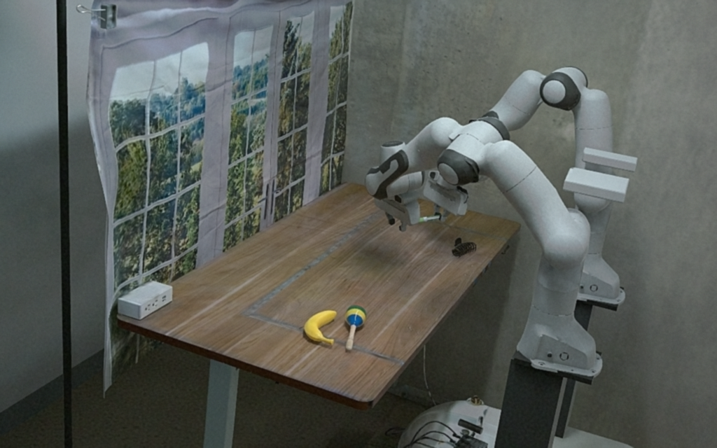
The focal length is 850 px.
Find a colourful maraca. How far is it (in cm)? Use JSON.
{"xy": [358, 317], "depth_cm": 228.5}
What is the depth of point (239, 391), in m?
3.519
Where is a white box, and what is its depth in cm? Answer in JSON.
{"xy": [159, 298], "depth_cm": 228.0}
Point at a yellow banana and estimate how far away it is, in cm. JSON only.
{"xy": [310, 329], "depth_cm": 221.5}
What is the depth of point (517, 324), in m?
3.391
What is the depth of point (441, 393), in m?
3.610
